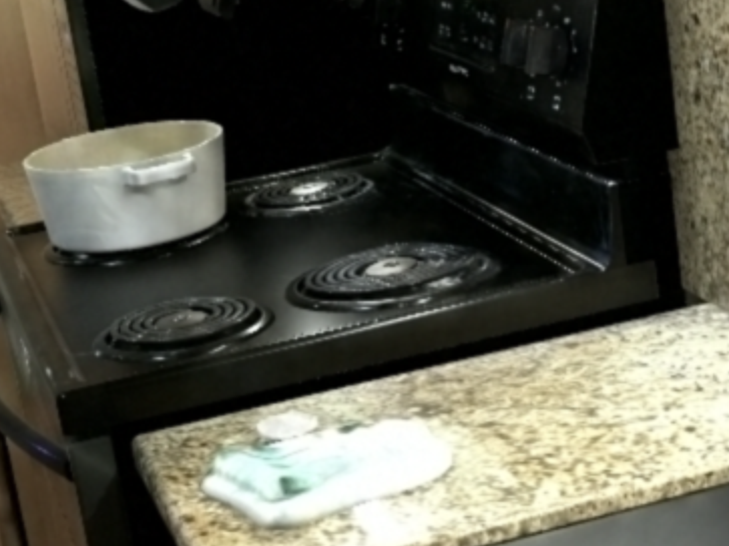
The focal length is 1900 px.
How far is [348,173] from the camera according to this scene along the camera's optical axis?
2.488 meters

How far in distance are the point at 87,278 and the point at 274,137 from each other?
582 millimetres

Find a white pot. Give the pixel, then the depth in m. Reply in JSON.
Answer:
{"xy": [111, 193], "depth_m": 2.231}

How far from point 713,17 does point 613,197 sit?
211 millimetres

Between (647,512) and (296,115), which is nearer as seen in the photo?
(647,512)

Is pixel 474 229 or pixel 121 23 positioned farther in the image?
pixel 121 23

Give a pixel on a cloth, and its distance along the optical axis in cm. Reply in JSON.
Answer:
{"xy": [322, 490], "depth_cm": 157.2}

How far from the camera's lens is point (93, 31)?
8.615ft

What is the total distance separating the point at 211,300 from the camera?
6.572 feet

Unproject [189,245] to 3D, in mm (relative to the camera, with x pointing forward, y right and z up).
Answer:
(2289, -211, 33)

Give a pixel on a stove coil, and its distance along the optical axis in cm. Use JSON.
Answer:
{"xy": [402, 261], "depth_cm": 202.8}

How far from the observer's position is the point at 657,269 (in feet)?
6.349

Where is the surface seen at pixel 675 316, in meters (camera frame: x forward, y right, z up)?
(1.924, 0.316, -0.044)

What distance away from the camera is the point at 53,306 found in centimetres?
212.6

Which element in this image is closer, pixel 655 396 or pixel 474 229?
pixel 655 396

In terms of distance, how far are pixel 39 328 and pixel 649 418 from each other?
2.283ft

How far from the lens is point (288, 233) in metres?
2.286

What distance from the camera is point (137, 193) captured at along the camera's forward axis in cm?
223.4

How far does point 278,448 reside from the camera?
167.1 cm

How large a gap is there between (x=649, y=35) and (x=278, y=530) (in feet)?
2.163
